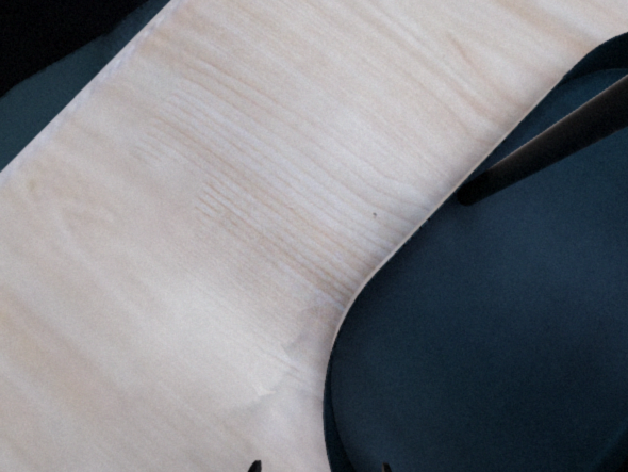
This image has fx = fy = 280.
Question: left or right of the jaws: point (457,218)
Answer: right

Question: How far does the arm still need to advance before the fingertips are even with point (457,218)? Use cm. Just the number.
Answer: 8.8

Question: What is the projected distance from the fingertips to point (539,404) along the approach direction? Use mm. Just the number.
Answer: 50

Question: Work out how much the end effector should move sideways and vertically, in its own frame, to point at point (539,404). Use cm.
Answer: right by 10.5, down by 2.9

